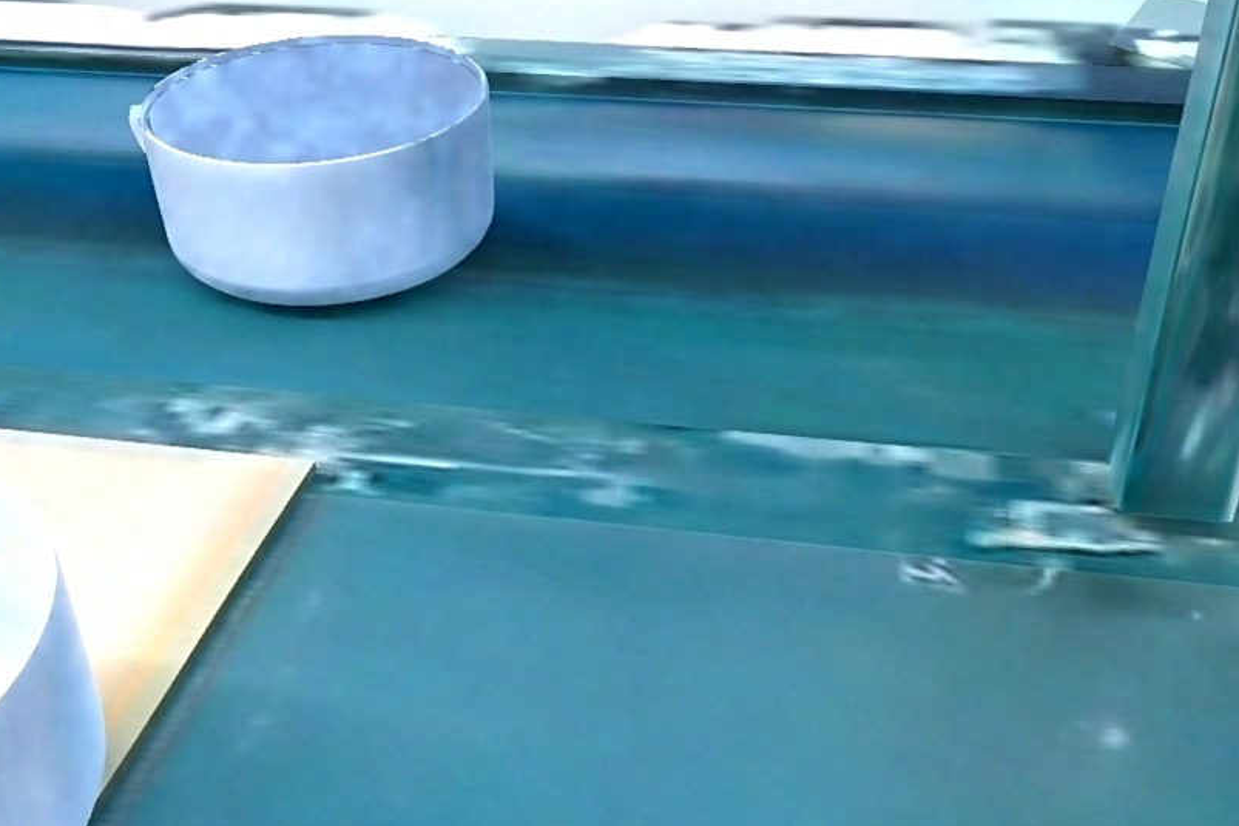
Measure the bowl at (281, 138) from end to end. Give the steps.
Real size ≈ 16.1 cm
Endpoints: (152, 184), (491, 155)
Apparent size = √((491 - 152)² + (184 - 155)²) = 340 px
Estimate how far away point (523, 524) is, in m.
0.532
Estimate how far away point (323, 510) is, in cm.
54.2
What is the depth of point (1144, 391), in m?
0.496
